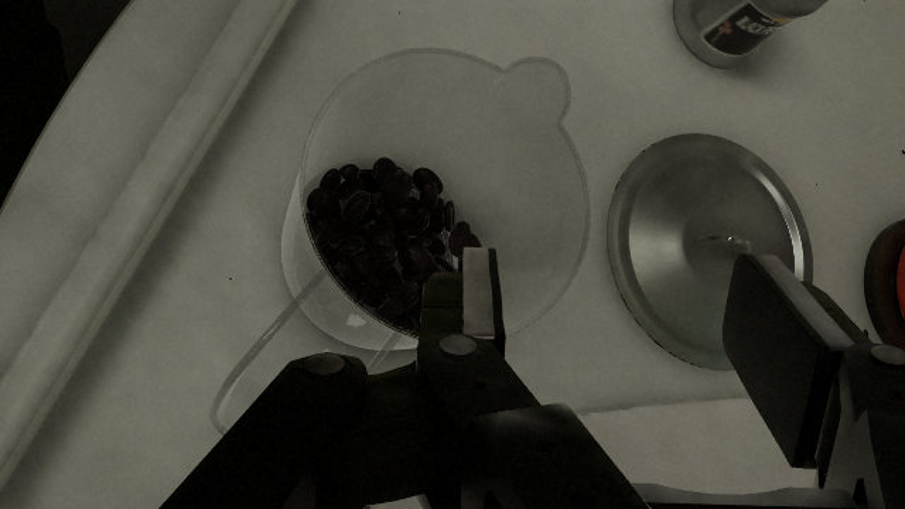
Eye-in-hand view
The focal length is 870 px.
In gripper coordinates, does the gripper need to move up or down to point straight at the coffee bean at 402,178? For pointing at the coffee bean at 402,178, the required vertical shift in gripper coordinates is down.
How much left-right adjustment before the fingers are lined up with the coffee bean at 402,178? It's 48 mm left.
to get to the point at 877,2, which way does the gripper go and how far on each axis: Estimate: 173 mm right, 23 mm up and 274 mm forward.
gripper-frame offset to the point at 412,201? The fingertips will meet the point at 412,201 after a gripper-frame move of 45 mm left, 28 mm down and 135 mm forward.
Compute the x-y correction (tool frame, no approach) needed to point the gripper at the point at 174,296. Move 120 mm left and 47 mm down.
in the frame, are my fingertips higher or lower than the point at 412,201 The fingertips are lower in the frame.
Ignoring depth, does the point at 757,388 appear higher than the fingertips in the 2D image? No.
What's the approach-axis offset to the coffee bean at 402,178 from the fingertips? Looks like 125 mm.
